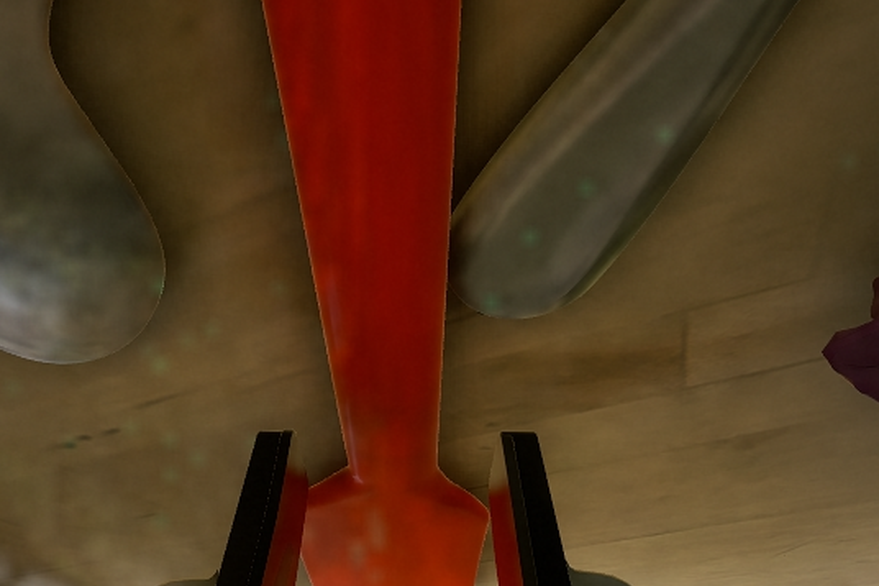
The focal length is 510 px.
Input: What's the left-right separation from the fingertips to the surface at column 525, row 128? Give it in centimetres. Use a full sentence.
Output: Compared with the fingertips, the surface at column 525, row 128 sits off to the side by 1.7 cm right.
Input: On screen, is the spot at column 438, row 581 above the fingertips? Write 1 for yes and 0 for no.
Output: 0.
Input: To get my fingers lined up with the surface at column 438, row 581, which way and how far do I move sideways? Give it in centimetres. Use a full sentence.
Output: The side offset from the fingertips to the surface at column 438, row 581 works out to 1.2 cm right.
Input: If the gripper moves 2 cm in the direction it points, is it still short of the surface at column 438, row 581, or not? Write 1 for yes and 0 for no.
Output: 0
